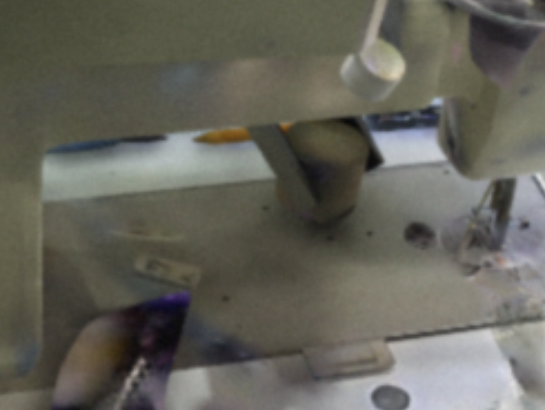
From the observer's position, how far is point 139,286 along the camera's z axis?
4.333 feet

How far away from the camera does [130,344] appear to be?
1.24m

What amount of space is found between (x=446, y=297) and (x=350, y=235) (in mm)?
88

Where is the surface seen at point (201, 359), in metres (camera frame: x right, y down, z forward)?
(-0.046, 0.100, 1.270)

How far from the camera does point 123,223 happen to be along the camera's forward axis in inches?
53.96

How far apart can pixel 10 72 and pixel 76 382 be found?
0.20 m

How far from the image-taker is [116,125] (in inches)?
46.22

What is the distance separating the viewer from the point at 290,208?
1377 millimetres

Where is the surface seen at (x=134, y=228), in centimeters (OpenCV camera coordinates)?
(-9.6, 1.6, 136.8)

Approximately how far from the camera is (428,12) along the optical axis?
3.936 feet

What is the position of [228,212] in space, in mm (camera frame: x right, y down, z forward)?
(-31, 6, 1393)

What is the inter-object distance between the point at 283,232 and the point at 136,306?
0.503ft

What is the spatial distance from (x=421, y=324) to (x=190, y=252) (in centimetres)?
16.7

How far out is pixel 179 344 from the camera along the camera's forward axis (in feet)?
4.20

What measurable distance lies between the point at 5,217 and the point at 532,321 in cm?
38.0

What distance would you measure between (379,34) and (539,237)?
11.04 inches

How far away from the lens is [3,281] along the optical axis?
1202 millimetres

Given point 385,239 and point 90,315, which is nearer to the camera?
point 90,315

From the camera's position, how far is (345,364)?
127.9cm
